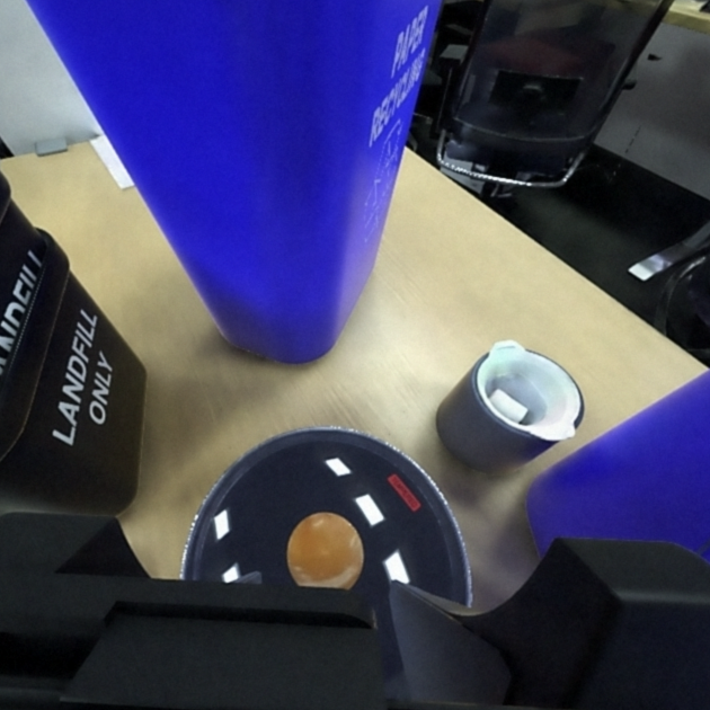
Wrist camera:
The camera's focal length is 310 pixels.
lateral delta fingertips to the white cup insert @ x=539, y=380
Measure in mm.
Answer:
180mm right, more or less.
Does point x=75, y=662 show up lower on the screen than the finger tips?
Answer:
Yes.
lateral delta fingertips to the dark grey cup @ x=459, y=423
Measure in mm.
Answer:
115mm right, more or less.
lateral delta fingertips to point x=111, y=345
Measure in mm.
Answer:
188mm left, more or less.
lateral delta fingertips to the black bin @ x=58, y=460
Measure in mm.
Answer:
161mm left, more or less.
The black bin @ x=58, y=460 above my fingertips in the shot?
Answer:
Yes.
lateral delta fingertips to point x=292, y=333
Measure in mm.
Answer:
37mm left, more or less.
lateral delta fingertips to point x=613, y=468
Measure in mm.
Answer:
170mm right, more or less.
